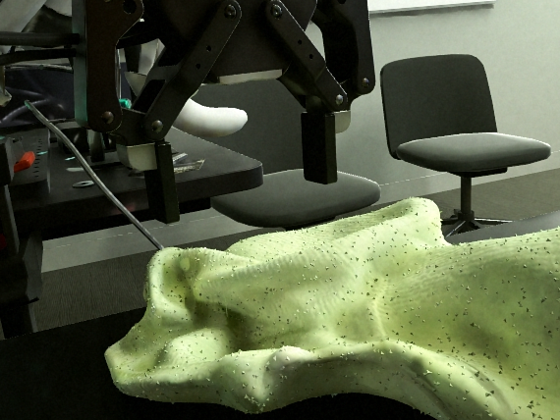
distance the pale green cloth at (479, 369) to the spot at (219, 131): 0.401 m.
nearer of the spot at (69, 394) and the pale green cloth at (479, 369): The pale green cloth at (479, 369).
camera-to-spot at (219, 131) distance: 0.536 m.
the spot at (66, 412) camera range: 0.226 m.
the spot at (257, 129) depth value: 1.938 m.
